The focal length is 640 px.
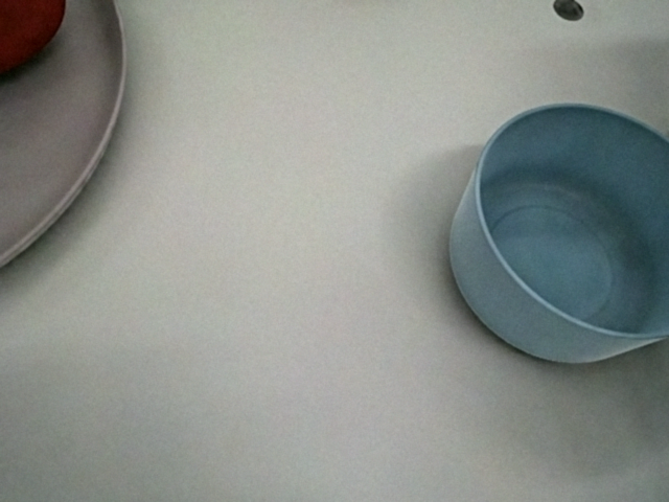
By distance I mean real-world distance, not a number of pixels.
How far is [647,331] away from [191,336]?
0.645ft

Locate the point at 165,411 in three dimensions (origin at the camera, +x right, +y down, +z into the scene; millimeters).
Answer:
(-67, 64, 254)

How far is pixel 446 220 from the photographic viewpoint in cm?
31.3

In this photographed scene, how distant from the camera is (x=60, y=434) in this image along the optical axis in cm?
24.5

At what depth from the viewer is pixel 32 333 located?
26.1cm

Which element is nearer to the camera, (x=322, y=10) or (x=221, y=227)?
(x=221, y=227)

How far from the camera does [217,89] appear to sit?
32.8 cm

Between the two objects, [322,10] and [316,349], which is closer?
[316,349]

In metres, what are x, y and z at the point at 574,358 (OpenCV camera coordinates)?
(0.102, 0.046, 0.271)

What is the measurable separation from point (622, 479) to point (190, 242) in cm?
21.2

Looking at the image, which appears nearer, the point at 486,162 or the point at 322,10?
the point at 486,162

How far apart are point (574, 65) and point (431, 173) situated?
12.3 centimetres

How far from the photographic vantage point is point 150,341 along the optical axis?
266 mm

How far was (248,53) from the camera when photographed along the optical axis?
34.2cm

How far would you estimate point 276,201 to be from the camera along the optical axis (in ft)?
1.00

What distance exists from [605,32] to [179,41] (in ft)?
0.83

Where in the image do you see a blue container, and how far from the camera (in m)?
(530,229), 0.312 m

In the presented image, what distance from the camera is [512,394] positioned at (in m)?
0.28
